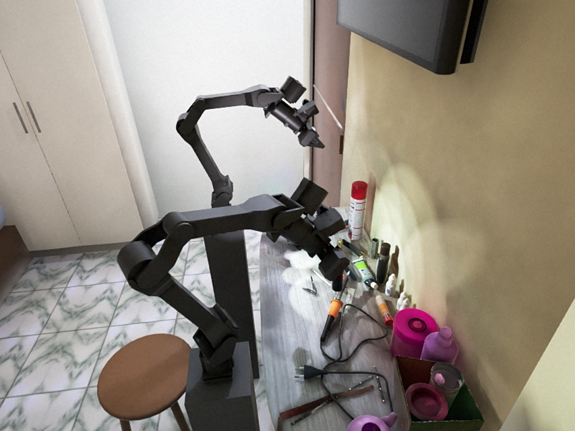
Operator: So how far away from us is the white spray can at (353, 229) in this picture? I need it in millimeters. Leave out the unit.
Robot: 1200
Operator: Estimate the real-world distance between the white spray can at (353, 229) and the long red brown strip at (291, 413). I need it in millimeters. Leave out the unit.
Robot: 618
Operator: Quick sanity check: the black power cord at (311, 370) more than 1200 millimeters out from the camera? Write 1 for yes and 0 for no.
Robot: 0
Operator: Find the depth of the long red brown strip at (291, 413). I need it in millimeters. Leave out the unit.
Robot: 742
